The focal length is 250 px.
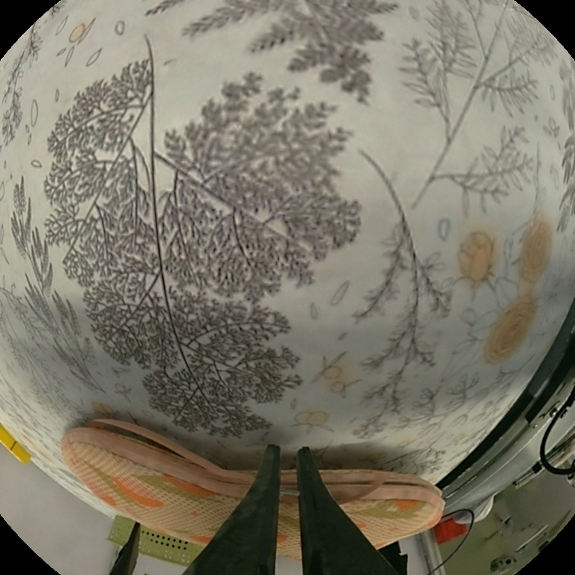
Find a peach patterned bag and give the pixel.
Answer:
(180, 511)

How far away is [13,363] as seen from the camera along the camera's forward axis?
0.310ft

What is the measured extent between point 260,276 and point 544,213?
0.12 meters

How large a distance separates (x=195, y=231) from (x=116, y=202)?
0.091ft

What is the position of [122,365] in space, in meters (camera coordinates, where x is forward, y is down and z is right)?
(0.088, 0.033, -0.070)

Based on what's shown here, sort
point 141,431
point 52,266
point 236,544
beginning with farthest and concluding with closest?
point 141,431 > point 52,266 > point 236,544

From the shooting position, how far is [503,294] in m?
0.08

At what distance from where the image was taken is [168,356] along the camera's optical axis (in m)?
0.09

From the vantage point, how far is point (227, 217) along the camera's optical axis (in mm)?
64

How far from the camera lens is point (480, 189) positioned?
0.197ft

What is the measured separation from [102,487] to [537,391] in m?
0.33

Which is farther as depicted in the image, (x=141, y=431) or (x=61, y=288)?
(x=141, y=431)

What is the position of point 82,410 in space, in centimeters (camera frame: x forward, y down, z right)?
(10.8, 7.7, -12.8)

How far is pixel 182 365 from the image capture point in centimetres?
8.7

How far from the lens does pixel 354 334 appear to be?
82 millimetres

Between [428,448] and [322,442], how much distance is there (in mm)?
86

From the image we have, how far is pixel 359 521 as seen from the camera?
9.3 centimetres

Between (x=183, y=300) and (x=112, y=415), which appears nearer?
(x=183, y=300)
